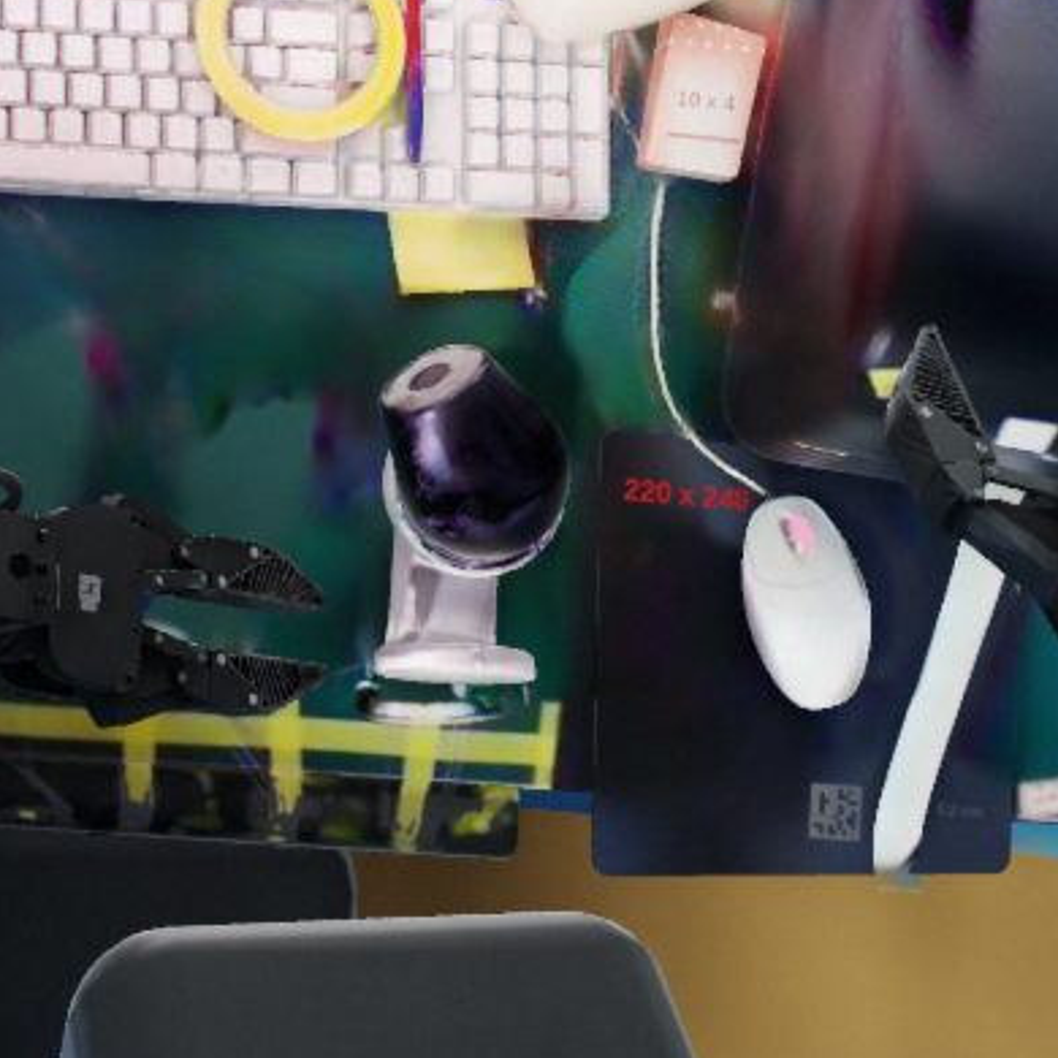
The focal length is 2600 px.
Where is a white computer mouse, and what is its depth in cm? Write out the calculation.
Position in the image: (790, 598)
Endpoints: (785, 496), (827, 707)
Apparent span = √((827 - 785)² + (707 - 496)²) = 215 px
Physical span ≈ 10.9 cm
Distance = focal length · physical span / apparent span = 2600 · 10.9 / 215 = 131.8 cm
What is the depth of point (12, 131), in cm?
124.8
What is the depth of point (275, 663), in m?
1.145
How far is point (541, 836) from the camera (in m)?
2.061
